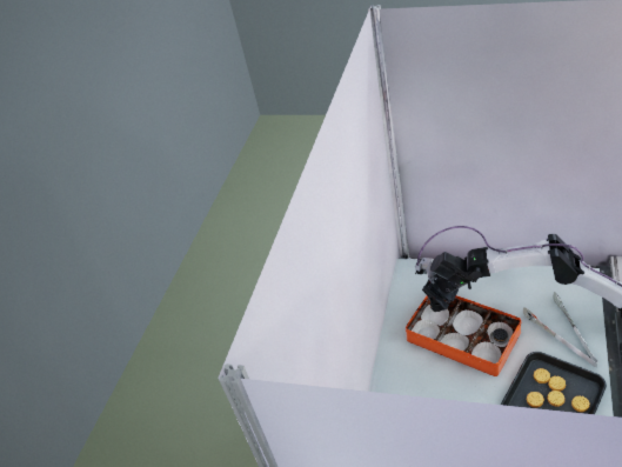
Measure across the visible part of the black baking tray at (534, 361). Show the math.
True size: about 26.0 cm
Edge pixels: (514, 377), (606, 387)
Size in the image = sqrt((606 - 514)^2 + (387 - 377)^2) = 93 px
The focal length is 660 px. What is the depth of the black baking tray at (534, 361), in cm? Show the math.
Depth = focal length * true size / size in the image = 660 * 26.0 / 93 = 184.5 cm
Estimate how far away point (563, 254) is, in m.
1.859
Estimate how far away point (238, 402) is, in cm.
99.9
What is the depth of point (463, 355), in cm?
200.8
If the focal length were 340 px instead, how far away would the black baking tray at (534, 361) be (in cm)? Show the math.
Depth = focal length * true size / size in the image = 340 * 26.0 / 93 = 95.1 cm
